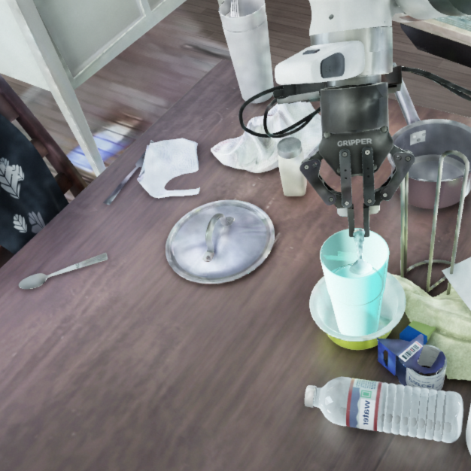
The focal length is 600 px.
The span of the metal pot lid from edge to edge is nineteen centimetres.
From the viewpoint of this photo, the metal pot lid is one hundred two centimetres away.
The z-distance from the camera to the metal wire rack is seventy-nine centimetres.
